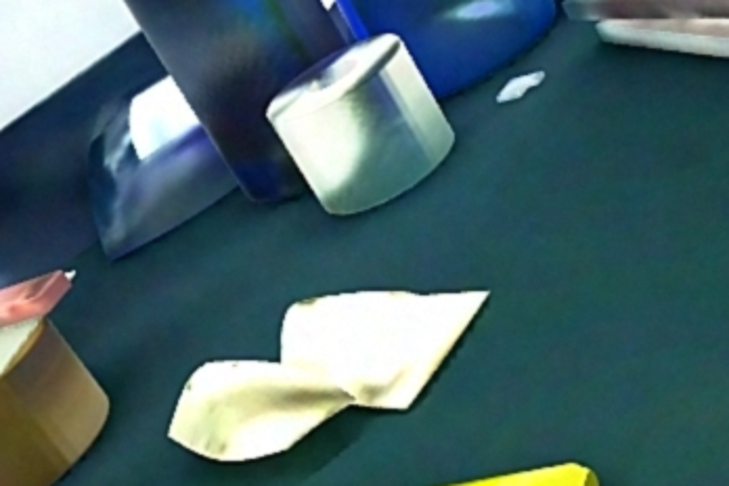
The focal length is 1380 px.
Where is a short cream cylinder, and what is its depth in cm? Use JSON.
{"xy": [342, 103], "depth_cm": 62.4}
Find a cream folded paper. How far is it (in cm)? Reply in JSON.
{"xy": [269, 399], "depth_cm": 49.8}
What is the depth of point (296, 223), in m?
0.684
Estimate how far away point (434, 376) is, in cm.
48.8
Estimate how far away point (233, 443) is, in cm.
49.0
